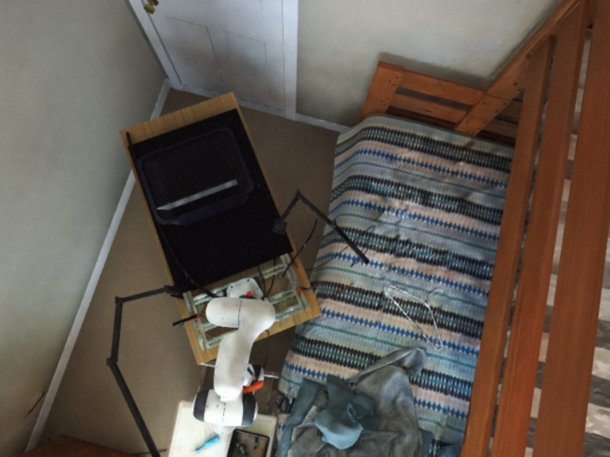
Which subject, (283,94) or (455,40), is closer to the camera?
(455,40)

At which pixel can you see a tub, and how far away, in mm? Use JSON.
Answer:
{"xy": [195, 212], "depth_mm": 1784}

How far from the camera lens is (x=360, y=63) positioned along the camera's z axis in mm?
2191

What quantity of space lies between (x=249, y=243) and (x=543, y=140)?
128.7cm

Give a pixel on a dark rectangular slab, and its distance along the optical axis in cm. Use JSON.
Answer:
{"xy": [204, 173], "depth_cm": 181.1}

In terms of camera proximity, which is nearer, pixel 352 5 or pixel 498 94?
pixel 352 5

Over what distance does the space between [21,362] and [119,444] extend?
2.629 feet

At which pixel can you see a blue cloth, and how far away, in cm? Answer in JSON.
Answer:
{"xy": [333, 422], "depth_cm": 182.9}

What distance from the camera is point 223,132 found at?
186.8 centimetres

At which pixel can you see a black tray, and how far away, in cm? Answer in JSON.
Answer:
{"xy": [251, 436], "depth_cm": 191.2}

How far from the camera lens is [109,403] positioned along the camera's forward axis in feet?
8.493

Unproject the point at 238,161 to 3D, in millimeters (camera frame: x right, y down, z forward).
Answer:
(-295, -298, 1845)

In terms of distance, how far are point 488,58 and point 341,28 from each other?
69.5 centimetres

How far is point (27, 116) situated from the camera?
69.06 inches

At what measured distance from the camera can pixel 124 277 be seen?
2.747m

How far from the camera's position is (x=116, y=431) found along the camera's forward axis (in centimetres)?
255.8

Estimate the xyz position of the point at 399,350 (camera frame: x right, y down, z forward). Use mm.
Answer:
(473, 607, 2066)

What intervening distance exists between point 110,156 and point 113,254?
2.219 feet

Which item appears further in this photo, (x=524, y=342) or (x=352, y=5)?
(x=352, y=5)

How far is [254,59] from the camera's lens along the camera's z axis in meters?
2.407

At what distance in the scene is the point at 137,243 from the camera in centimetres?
279.5
